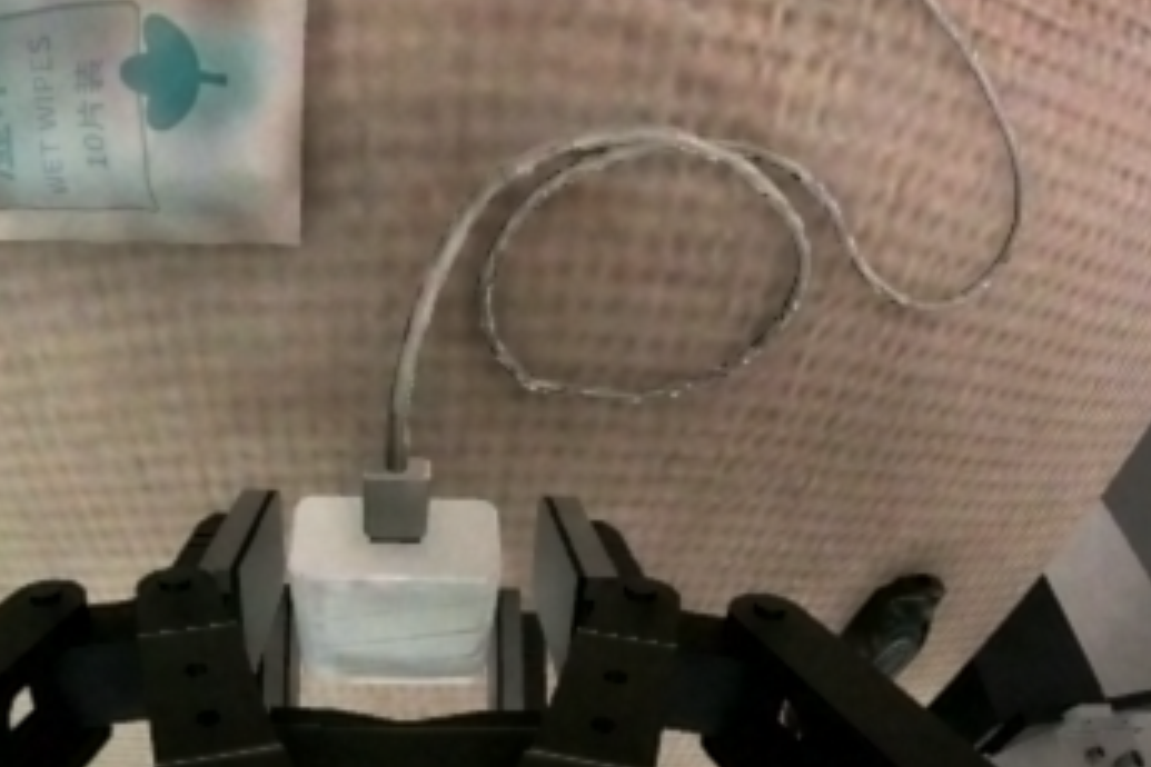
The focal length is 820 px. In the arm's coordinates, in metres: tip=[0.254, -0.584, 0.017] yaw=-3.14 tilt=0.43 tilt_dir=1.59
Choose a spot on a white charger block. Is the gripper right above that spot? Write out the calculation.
White charger block: at (341, 601)
Where the gripper would land: (412, 283)
Offset right in the picture ≈ -0.016 m
Offset up in the picture ≈ -0.043 m
Picture right, in the arm's axes = (cos(yaw), sin(yaw)) = (cos(-3.14), sin(-3.14)) = (-1.000, -0.002)
Picture up, in the arm's axes = (-sin(yaw), cos(yaw)) = (0.002, -1.000)
Move = offset right * picture right + offset up * picture up = -0.016 * (-1.000, -0.002) + (-0.043) * (0.002, -1.000) = (0.016, 0.043) m
Target = tip + move = (0.254, -0.584) + (0.016, 0.043) = (0.270, -0.541) m
Length of the move = sqrt(0.016^2 + 0.043^2) = 0.046 m
Lined up (within 0.02 m)? 0.046 >= 0.02, so no
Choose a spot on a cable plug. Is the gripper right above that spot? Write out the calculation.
Cable plug: at (388, 511)
Where the gripper would land: (412, 283)
Offset right in the picture ≈ -0.005 m
Offset up in the picture ≈ -0.021 m
Picture right, in the arm's axes = (cos(yaw), sin(yaw)) = (cos(-3.14), sin(-3.14)) = (-1.000, -0.002)
Picture up, in the arm's axes = (-sin(yaw), cos(yaw)) = (0.002, -1.000)
Move = offset right * picture right + offset up * picture up = -0.005 * (-1.000, -0.002) + (-0.021) * (0.002, -1.000) = (0.005, 0.021) m
Target = tip + move = (0.254, -0.584) + (0.005, 0.021) = (0.259, -0.563) m
Length of the move = sqrt(0.005^2 + 0.021^2) = 0.022 m
Lined up (within 0.02 m)? 0.022 >= 0.02, so no
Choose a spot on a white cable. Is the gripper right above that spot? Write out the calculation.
White cable: at (435, 275)
Where the gripper would land: (412, 283)
Offset right in the picture ≈ 0.004 m
Offset up in the picture ≈ 0.040 m
Picture right, in the arm's axes = (cos(yaw), sin(yaw)) = (cos(-3.14), sin(-3.14)) = (-1.000, -0.002)
Picture up, in the arm's axes = (-sin(yaw), cos(yaw)) = (0.002, -1.000)
Move = offset right * picture right + offset up * picture up = 0.004 * (-1.000, -0.002) + 0.040 * (0.002, -1.000) = (-0.004, -0.040) m
Target = tip + move = (0.254, -0.584) + (-0.004, -0.040) = (0.250, -0.624) m
Length of the move = sqrt((-0.004)^2 + (-0.040)^2) = 0.040 m
Lined up (within 0.02 m)? 0.040 >= 0.02, so no
